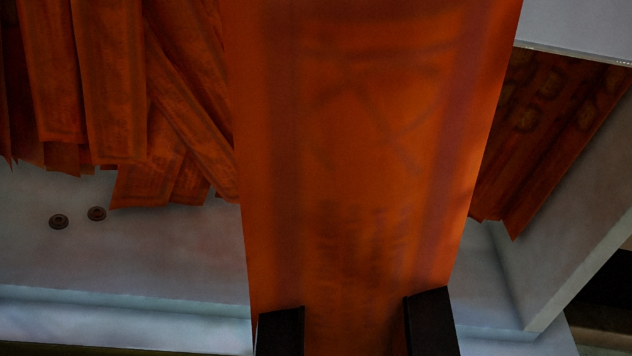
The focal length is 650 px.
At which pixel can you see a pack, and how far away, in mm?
(111,95), 308 mm

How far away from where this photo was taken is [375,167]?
0.073 metres

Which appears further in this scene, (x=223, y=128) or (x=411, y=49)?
(x=223, y=128)

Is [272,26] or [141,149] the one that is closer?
[272,26]

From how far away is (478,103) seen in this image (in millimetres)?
72

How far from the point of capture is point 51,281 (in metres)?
0.340

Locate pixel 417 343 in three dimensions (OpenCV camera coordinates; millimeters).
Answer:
(14, 23, 89)

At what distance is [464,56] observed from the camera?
2.61 inches

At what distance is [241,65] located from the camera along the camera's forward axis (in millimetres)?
64

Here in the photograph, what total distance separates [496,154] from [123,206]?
0.218 meters

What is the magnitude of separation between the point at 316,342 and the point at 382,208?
3.2cm

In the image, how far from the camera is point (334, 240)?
8.2 cm

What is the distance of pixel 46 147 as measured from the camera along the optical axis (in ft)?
1.156

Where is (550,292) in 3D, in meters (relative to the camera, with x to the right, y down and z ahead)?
(0.133, 0.065, 0.370)

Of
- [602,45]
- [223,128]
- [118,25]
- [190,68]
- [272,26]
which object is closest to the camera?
[272,26]

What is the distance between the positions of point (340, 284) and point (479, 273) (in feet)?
1.141

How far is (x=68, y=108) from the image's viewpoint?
0.318 m
